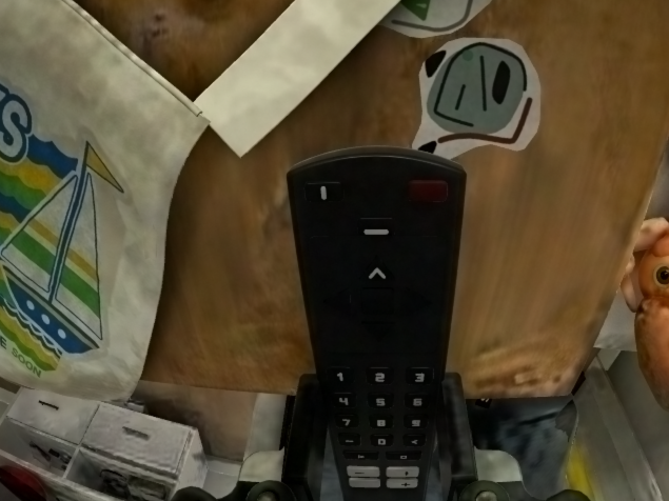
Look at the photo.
the cream tote bag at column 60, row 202 L-R distance from jaws: 14.9 cm to the left
forward gap from the fingertips along the tool axis to the cream tote bag: 5.4 cm
